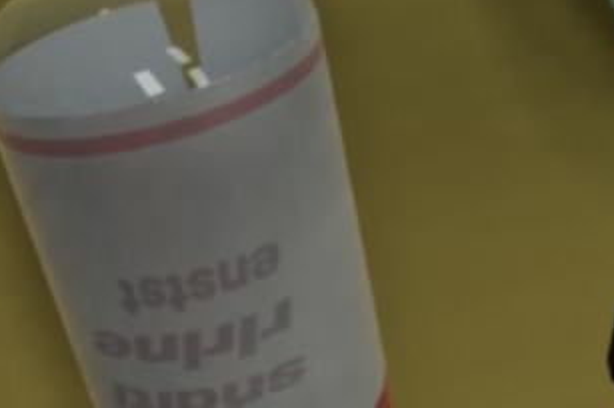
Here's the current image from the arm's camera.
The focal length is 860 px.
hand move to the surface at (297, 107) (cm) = 1 to the right / 1 up / 5 forward
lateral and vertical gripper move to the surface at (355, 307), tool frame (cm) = 2 to the right / 3 down
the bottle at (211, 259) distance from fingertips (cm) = 4
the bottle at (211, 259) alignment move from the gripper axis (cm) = 1 to the left / 1 down
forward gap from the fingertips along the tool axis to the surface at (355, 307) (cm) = 5
